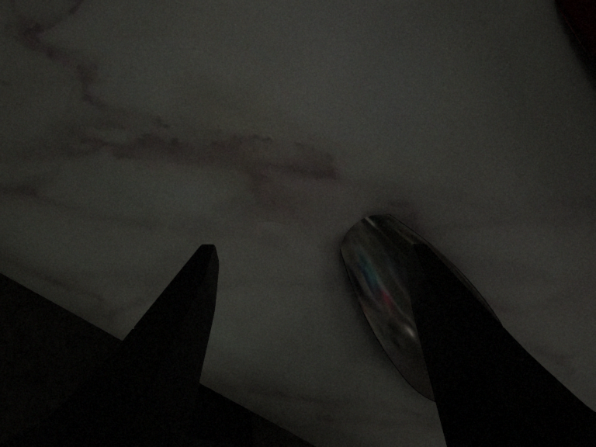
Of the spot at (320, 231) and the spot at (10, 330), which lies nearer to the camera? The spot at (320, 231) sits closer.
Between the spot at (543, 383) and the spot at (282, 379), which is nearer the lens? The spot at (543, 383) is closest.
What's the spatial distance between the spot at (282, 379) and the spot at (43, 170)? [cm] Approximately 29.3 centimetres.
what depth is the spot at (204, 163) at
[cm] 34.1 centimetres.
distance camera the spot at (432, 228)
[cm] That's 36.3 centimetres.
